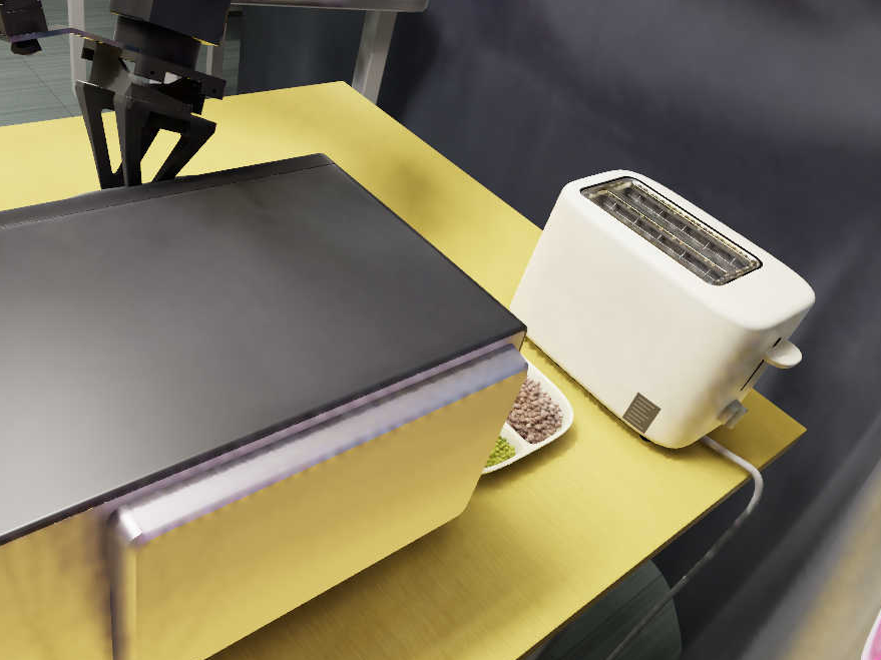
Input: From this photo, how wide is the white toaster at column 617, row 289?
A) 8.9 in
B) 4.2 in
Output: A
Input: Along the viewing direction, how far away is the white compartment tray at column 556, row 395?
A) 28.1 in
B) 74.2 in
C) 45.7 in
Output: A
Input: closer to camera: the white toaster at column 617, row 289 or the black toaster oven at column 208, row 346?
A) the white toaster
B) the black toaster oven
Output: B
